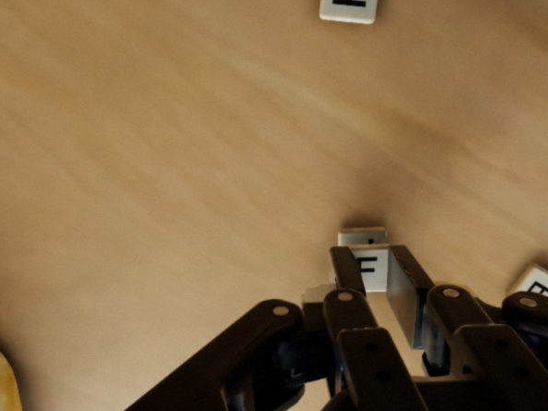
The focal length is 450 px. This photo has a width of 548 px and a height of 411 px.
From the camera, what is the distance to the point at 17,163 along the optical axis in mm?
171

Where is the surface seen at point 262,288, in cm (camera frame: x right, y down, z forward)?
(-0.5, 3.5, 18.6)

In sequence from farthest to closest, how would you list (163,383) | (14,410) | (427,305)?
(14,410) → (427,305) → (163,383)

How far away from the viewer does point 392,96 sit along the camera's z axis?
0.164 m

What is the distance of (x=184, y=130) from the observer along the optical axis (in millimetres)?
168

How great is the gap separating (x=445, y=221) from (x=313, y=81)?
0.076m

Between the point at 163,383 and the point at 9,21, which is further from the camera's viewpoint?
the point at 9,21

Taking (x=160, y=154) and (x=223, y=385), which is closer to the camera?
(x=223, y=385)

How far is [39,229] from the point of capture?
0.586 ft

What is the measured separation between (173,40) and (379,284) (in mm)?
116

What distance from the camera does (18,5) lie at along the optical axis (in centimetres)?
15.6

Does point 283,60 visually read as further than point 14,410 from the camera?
No

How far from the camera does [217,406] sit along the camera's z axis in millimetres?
84

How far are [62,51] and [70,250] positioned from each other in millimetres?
75

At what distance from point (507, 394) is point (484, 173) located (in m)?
0.111

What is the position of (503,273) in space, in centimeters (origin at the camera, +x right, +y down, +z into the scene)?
(9.5, 2.8, 18.4)

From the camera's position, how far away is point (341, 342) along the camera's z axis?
3.83 inches

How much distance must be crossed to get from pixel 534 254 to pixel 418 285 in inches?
3.14

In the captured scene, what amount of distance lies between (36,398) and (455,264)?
7.65 inches

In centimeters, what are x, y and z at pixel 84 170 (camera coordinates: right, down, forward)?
(-7.2, -1.3, 17.2)

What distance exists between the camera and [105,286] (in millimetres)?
186

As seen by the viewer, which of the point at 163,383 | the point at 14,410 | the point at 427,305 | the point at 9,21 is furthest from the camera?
the point at 14,410

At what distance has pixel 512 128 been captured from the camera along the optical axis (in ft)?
0.549
